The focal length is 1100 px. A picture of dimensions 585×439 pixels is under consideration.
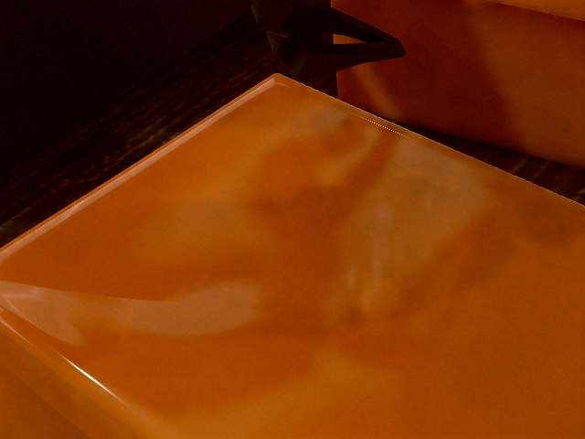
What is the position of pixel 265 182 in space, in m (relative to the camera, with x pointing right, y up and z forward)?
(-0.015, 0.020, 0.606)

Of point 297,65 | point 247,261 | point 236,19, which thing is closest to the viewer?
point 247,261

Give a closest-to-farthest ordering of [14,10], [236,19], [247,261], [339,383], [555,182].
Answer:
1. [339,383]
2. [247,261]
3. [14,10]
4. [555,182]
5. [236,19]

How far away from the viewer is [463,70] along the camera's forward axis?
86.8 cm

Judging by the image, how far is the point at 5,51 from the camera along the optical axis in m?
0.797

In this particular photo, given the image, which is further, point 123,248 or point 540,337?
point 123,248

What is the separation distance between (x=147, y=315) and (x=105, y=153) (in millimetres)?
427

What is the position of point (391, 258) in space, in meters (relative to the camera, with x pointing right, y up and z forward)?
(0.050, -0.019, 0.551)

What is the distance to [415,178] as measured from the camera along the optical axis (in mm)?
598

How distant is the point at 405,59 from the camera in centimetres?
89.2

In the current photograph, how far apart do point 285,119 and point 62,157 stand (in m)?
0.341

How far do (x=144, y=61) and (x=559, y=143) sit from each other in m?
0.347

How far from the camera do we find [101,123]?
0.966m

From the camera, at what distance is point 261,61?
1.031 m

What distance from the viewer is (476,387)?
1.566ft

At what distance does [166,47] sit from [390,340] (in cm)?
50.2

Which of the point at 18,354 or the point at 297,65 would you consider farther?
the point at 297,65

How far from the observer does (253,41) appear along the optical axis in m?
1.062

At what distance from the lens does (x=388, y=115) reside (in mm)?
939

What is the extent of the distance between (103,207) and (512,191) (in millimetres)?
218

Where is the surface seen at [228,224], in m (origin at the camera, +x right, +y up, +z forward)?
(-0.034, -0.003, 0.580)

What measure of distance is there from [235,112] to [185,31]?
0.316 m

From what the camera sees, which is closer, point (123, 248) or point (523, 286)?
point (523, 286)
